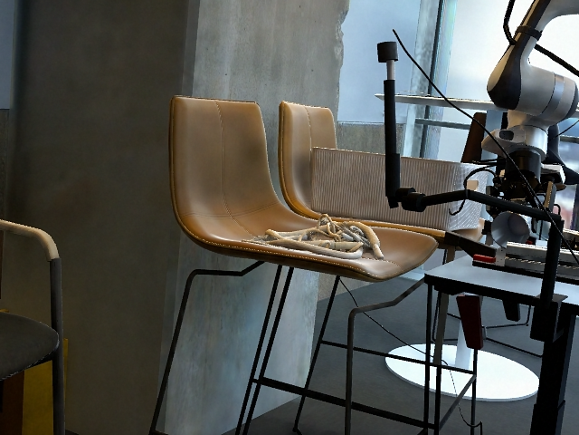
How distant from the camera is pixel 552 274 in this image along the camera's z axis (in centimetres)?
127.0

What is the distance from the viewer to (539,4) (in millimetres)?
1597

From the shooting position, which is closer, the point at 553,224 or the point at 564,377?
the point at 553,224

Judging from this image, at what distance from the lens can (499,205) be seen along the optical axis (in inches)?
48.14

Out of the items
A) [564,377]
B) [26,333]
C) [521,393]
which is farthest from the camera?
[521,393]

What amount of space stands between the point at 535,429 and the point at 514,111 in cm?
65.1

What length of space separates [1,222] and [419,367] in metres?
1.812

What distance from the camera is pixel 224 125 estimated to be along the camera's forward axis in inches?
70.39

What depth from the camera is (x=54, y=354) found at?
5.921ft

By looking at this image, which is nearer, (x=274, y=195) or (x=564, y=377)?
(x=564, y=377)

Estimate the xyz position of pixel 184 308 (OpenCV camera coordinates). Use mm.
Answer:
(-211, 182, 1628)

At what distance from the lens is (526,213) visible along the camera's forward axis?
123.9 centimetres

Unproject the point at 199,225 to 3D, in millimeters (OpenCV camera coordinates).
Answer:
(-179, 15, 1614)

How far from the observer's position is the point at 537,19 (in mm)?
1597

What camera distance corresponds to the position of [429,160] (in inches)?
73.00

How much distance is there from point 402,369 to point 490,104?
107.1cm

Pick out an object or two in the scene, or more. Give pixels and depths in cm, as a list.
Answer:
- grey armchair (17,355): 163.0 cm
- thick white rope (369,236): 170.9 cm
- frayed white cord (348,229): 168.5 cm
- brown leather chair (220,214): 175.7 cm

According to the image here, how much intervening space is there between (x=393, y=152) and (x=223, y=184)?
60.5cm
